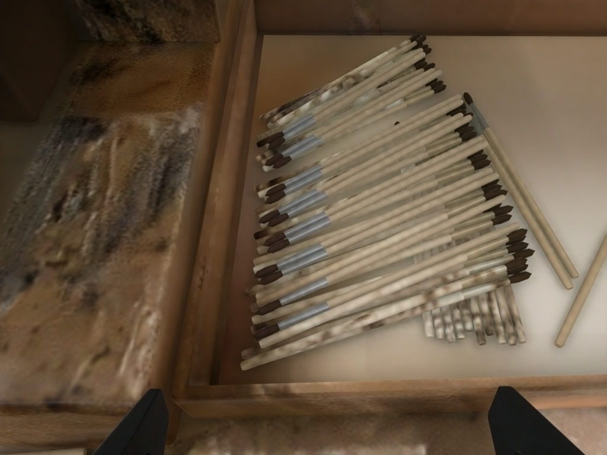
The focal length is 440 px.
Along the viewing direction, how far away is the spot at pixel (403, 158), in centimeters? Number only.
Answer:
36.5
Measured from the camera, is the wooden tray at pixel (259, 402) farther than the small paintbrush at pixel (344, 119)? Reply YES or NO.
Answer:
NO.
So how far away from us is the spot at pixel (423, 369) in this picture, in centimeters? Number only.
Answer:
27.6
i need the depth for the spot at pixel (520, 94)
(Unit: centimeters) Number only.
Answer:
42.6
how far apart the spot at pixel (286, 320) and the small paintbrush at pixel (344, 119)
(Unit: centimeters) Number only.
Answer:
19.5
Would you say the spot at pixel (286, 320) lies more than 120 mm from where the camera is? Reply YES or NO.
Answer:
YES.
